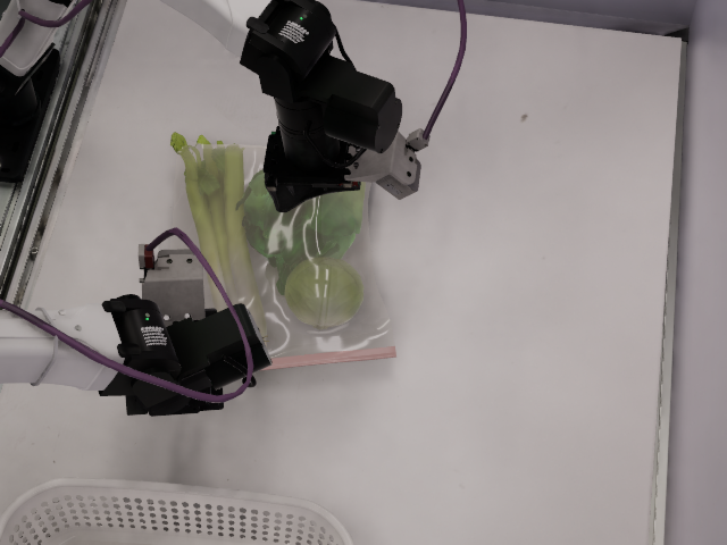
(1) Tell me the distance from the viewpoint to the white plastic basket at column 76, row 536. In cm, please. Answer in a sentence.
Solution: The distance between the lens and the white plastic basket at column 76, row 536 is 154cm.
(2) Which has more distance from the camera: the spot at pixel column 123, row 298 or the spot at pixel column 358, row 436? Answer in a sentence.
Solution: Between the spot at pixel column 358, row 436 and the spot at pixel column 123, row 298, the greater distance from the camera belongs to the spot at pixel column 358, row 436.
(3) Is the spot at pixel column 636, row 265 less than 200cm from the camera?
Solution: yep
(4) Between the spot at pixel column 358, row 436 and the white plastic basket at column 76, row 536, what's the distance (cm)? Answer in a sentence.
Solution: The distance from the spot at pixel column 358, row 436 to the white plastic basket at column 76, row 536 is 31cm.
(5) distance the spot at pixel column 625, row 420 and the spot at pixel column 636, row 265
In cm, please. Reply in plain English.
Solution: Straight-line distance, the spot at pixel column 625, row 420 to the spot at pixel column 636, row 265: 20cm.
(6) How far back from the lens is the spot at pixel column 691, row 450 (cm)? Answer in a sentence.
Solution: The spot at pixel column 691, row 450 appears at a camera distance of 149cm.
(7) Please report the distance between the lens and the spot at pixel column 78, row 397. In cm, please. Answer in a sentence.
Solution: From the viewpoint of this photo, the spot at pixel column 78, row 397 is 163cm away.
